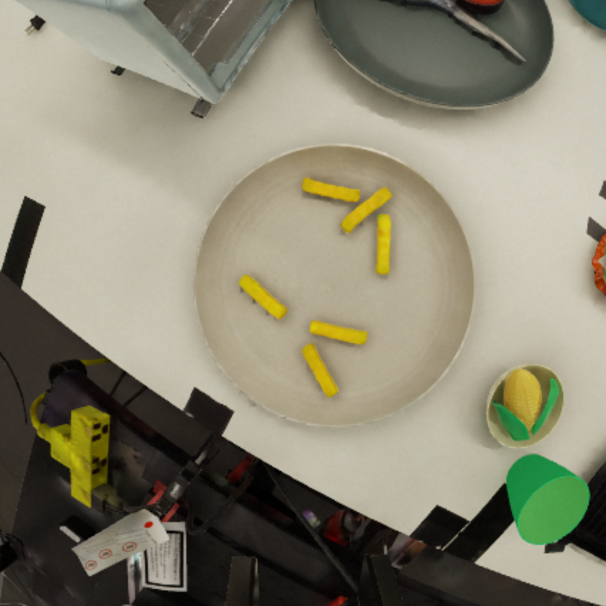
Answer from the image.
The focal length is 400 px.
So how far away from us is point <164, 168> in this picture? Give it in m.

~0.382 meters

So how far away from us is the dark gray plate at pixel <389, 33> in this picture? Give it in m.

~0.333 meters

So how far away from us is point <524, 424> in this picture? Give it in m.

~0.308 meters

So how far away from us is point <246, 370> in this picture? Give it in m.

~0.370 meters

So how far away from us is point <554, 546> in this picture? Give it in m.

~0.357 meters

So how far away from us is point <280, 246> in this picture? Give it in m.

~0.367 meters

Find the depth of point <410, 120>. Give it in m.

~0.346 meters

